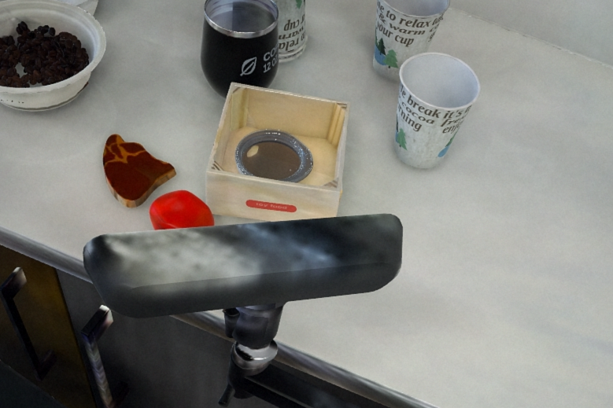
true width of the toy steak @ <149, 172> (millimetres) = 67
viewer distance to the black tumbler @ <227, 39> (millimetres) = 767
